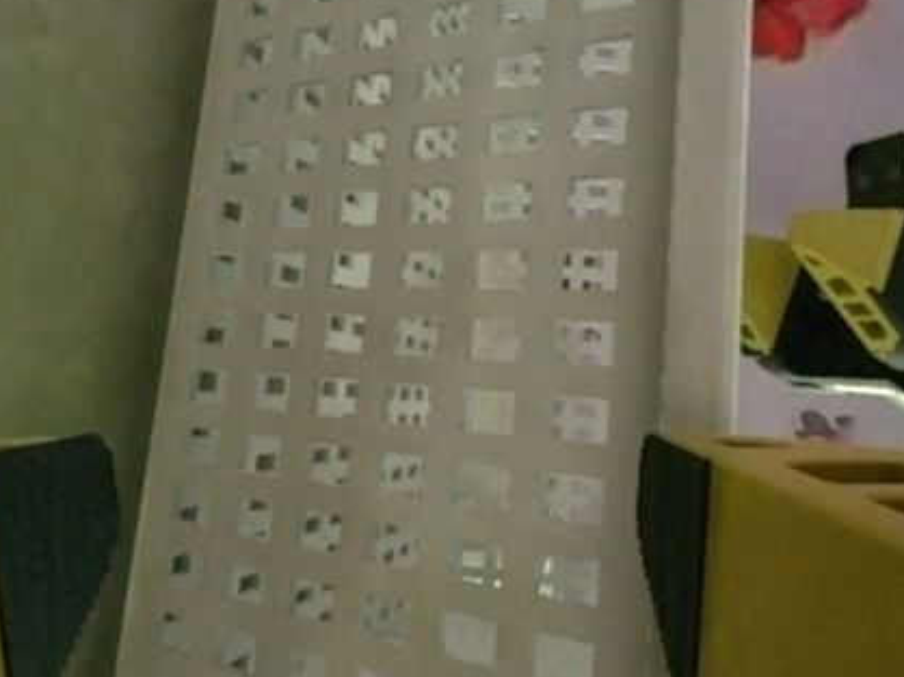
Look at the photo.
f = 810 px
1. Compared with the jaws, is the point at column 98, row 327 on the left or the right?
Left.
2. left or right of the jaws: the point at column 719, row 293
Right.
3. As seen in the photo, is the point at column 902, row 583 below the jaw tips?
Yes.
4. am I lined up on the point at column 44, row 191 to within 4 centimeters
No.
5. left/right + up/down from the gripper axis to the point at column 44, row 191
Left 6.0 centimeters, up 2.2 centimeters.
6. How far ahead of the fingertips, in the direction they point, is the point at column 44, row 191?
5.3 centimeters.
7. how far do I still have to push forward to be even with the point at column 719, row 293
1.0 centimeters.
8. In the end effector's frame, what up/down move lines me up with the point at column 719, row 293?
Up 1.9 centimeters.
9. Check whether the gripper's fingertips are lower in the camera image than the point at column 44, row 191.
Yes.
